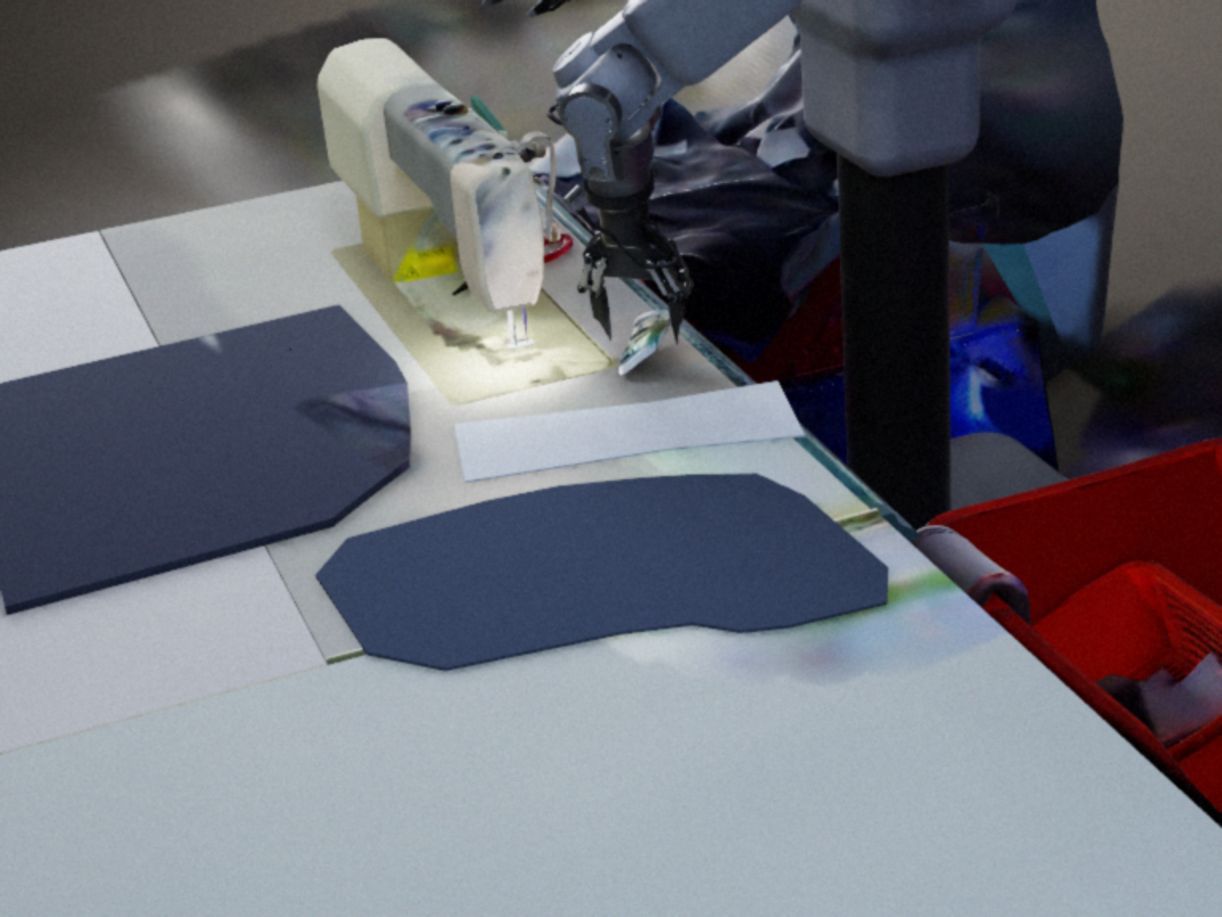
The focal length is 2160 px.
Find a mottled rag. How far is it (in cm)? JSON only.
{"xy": [648, 339], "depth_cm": 223.3}
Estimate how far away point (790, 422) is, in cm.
210.8
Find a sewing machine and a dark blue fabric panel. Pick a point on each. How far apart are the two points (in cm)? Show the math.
Sewing machine: pixel (436, 155), depth ≈ 224.3 cm
Dark blue fabric panel: pixel (759, 529), depth ≈ 192.6 cm
Difference across the image ≈ 49.0 cm
Depth difference = 224.3 - 192.6 = 31.7 cm
Total distance = sqrt(difference across the image^2 + depth difference^2) = sqrt(49.0^2 + 31.7^2) = 58.4 cm
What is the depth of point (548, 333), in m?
2.342
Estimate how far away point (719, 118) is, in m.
3.219
